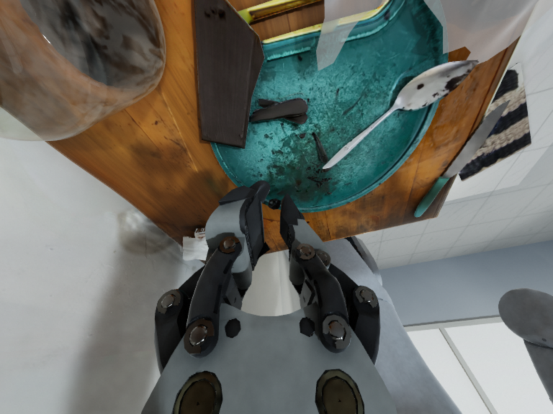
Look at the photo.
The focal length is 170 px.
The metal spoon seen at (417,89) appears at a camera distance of 20.2 cm.
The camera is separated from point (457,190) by 138.2 cm.
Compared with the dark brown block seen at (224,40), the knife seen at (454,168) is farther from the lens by 13.6 cm.
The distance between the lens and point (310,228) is 10.2 cm.
